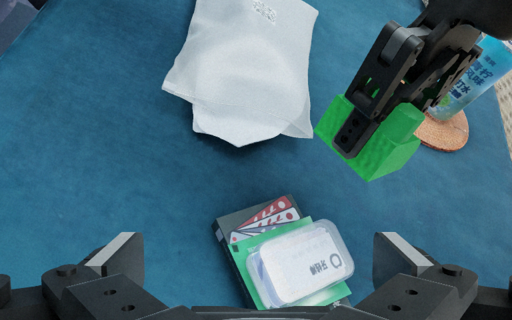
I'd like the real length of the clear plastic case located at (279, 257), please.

94 mm

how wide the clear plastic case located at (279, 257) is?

58 mm

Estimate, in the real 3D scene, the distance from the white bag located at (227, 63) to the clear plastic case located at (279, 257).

234 mm

